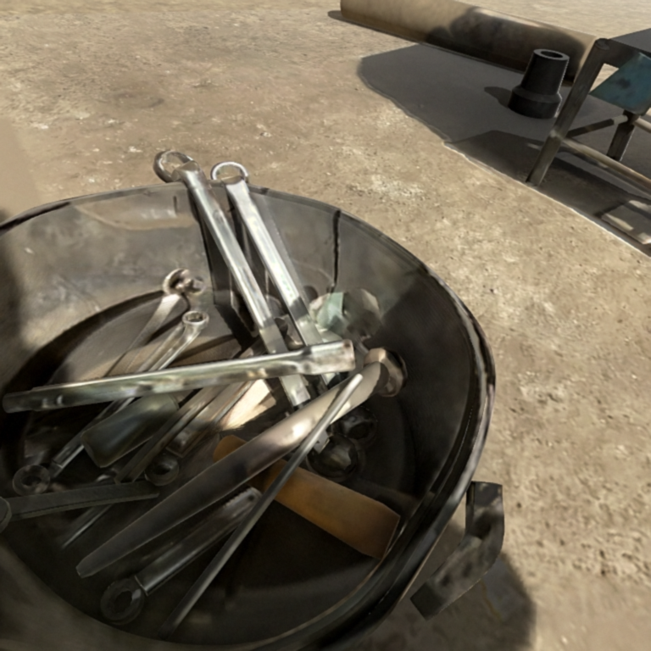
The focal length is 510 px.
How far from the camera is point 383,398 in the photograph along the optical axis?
413 mm

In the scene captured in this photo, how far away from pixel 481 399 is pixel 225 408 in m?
0.190

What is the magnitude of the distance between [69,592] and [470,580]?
0.220 meters

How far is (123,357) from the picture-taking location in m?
0.418

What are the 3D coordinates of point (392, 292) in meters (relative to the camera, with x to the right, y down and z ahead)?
(0.048, -0.024, 0.362)

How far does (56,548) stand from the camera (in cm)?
30.4

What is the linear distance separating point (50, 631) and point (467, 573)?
0.616ft

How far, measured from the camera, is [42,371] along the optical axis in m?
0.392

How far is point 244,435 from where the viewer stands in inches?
14.75

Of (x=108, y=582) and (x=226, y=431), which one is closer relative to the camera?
(x=108, y=582)

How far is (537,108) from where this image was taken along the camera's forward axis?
3.280 feet

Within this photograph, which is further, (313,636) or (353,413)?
(353,413)

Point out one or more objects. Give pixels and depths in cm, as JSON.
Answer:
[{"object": "thin metal rod", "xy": [193, 591], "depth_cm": 28.2}, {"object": "short ring spanner", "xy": [203, 540], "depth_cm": 30.9}, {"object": "blue stool", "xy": [631, 86], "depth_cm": 57.4}]

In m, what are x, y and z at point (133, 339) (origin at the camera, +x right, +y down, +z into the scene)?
(-0.164, 0.012, 0.434)

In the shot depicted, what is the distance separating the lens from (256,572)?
305 millimetres

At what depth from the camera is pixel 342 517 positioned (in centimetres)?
30.7

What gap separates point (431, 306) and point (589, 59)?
0.479 meters
